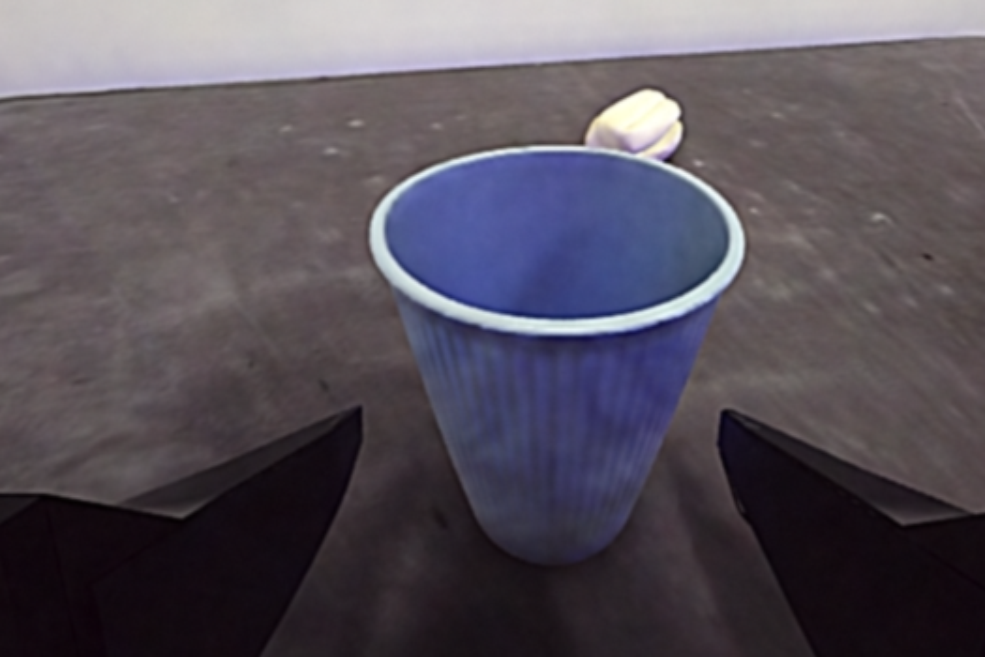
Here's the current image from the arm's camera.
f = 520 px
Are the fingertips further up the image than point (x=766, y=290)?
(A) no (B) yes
A
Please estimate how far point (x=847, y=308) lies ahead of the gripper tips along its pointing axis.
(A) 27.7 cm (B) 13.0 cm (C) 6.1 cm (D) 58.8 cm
B
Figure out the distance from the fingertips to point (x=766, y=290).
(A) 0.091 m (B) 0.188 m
B
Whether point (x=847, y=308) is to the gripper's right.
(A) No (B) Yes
B
